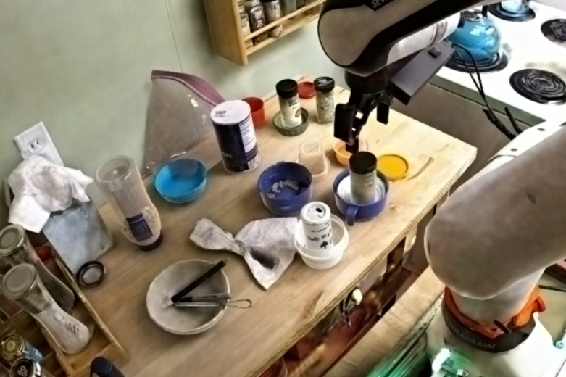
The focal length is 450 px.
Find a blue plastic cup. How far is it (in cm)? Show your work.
Position in the image: (283, 204)
Endpoints: (258, 187), (311, 187)
Apparent size = 311 − 258 = 53 px
Physical size ≈ 10.6 cm
Distance from the camera = focal length × physical size ÷ apparent size = 450 × 10.6 ÷ 53 = 90.0 cm
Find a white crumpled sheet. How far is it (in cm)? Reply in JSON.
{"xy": [38, 200], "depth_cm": 73.2}
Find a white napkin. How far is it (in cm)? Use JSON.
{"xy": [280, 249], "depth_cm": 79.2}
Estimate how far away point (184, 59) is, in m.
0.978
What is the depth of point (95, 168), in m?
0.907
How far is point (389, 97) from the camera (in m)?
0.723
